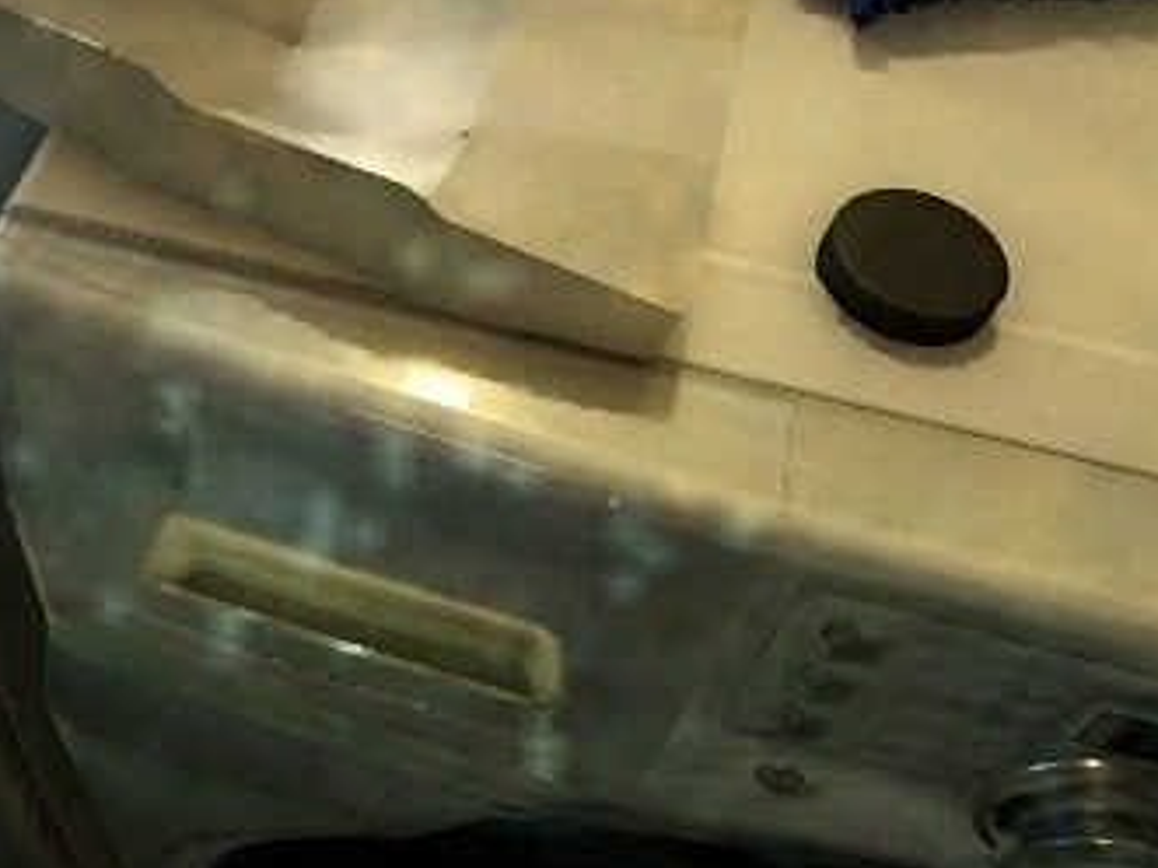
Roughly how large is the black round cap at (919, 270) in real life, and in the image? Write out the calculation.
Real size ≈ 5.1 cm
Endpoints: (829, 225), (996, 309)
Apparent size = sqrt((996 - 829)^2 + (309 - 225)^2) = 187 px
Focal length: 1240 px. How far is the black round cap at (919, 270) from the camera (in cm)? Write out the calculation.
Distance from the camera = focal length * real size / apparent size = 1240 * 5.1 / 187 = 33.8 cm
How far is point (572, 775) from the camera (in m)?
0.421
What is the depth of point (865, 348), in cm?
34.4
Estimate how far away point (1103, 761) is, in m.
0.342
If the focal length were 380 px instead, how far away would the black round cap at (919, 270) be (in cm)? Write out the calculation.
Distance from the camera = focal length * real size / apparent size = 380 * 5.1 / 187 = 10.4 cm
